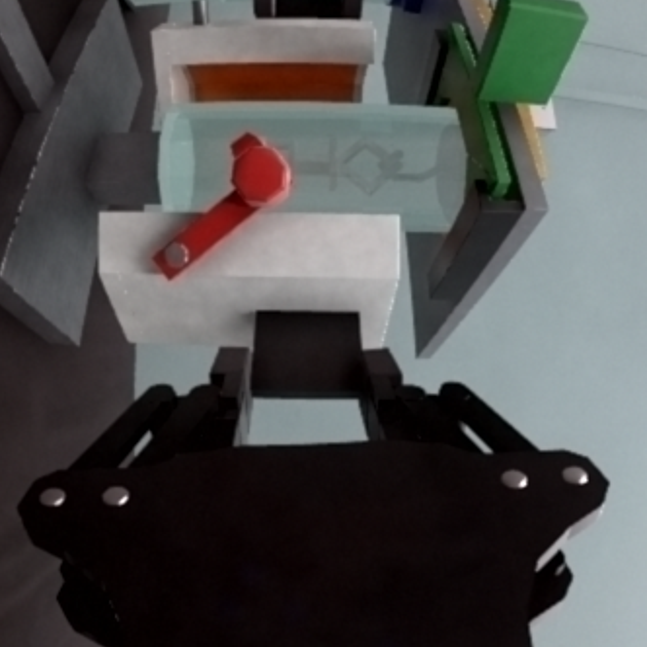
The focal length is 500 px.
Q: I'd like to know the distance between the grey stand at pixel (314, 324) and point (494, 416). I need it in cm. Roughly is fine. Tell me briefly.
A: Straight line: 6 cm.
Q: Tell which is farther away: point (474, 316) or the grey stand at pixel (314, 324). Tell me briefly.
A: I'd go with point (474, 316).
Q: Say the depth of point (312, 303). I need it in cm. Roughly is fine. Tell me briefly.
A: Approximately 14 cm.
Q: What distance separates point (492, 244) from the camera? I need it in cm. Roughly is fine. Tell me briefly.
A: That's 15 cm.
Q: Which one is deeper in the image, point (32, 291) or point (108, 382)? Tell me briefly.
A: Point (108, 382) lies farther out.
Q: Give the depth of point (494, 416) relative to the camera. I need it in cm. Roughly is fine. Tell me briefly.
A: That's 10 cm.
Q: Estimate the camera's range to point (205, 511). I need it in cm. Roughly is fine. Tell me briefly.
A: It's about 7 cm away.
